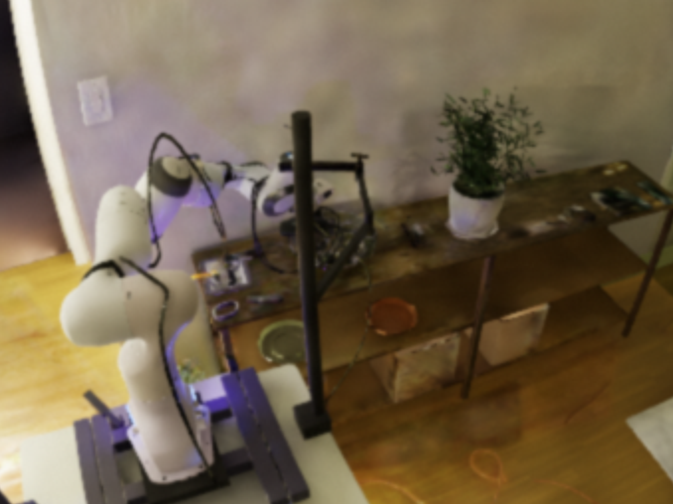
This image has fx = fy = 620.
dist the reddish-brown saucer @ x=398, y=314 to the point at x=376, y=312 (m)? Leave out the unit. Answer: 0.08
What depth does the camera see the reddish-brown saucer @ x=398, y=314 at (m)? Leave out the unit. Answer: 2.16
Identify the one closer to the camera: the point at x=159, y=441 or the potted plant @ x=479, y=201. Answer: point at x=159, y=441
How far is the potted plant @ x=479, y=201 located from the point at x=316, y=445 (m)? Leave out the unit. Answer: 0.93
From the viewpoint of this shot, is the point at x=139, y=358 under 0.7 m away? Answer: no
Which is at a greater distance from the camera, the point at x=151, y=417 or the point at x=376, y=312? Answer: point at x=376, y=312
